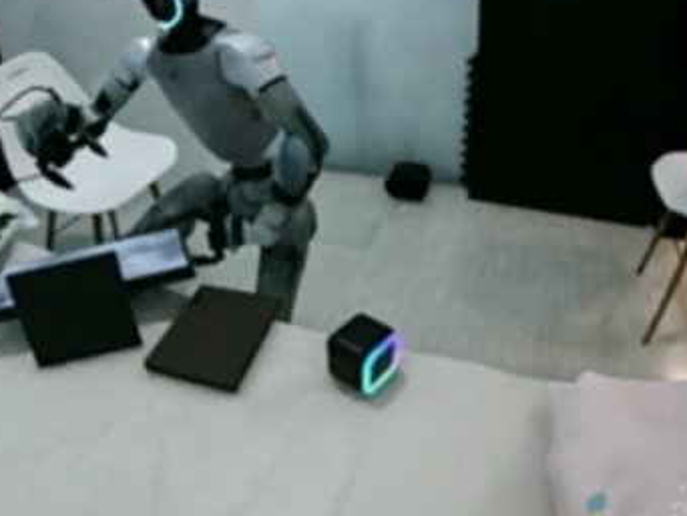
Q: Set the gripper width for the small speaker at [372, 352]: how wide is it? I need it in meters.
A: 0.102
